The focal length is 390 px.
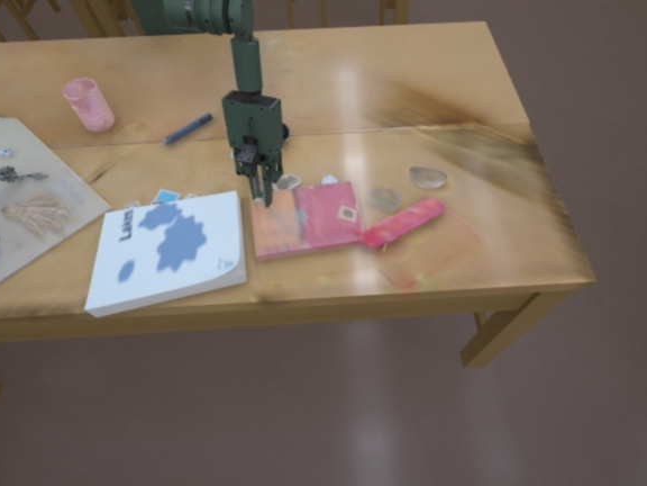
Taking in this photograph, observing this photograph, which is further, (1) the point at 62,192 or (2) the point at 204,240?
(1) the point at 62,192

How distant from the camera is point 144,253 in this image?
797 mm

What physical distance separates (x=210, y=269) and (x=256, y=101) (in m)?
0.326

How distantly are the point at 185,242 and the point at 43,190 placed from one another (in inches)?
16.40

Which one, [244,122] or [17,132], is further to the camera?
[17,132]

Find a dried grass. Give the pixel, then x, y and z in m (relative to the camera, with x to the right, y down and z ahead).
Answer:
(15,208), at (-0.695, -0.077, 0.916)

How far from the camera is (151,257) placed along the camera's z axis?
792mm

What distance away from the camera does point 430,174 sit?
0.905 m

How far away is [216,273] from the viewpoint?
0.758 meters

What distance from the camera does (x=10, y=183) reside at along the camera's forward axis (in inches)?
37.83

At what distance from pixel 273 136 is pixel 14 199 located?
0.676 meters

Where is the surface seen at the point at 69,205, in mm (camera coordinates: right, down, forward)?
(-578, -86, 917)

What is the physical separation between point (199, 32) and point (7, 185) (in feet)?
2.601

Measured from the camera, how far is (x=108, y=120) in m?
1.035

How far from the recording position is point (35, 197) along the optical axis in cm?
93.5

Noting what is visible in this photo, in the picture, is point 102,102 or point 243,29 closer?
point 243,29

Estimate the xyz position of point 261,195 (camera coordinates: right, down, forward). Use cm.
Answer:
(-13.0, -9.9, 81.1)

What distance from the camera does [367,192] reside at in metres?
0.888

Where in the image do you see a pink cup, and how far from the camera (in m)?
[91,107], 0.983 m
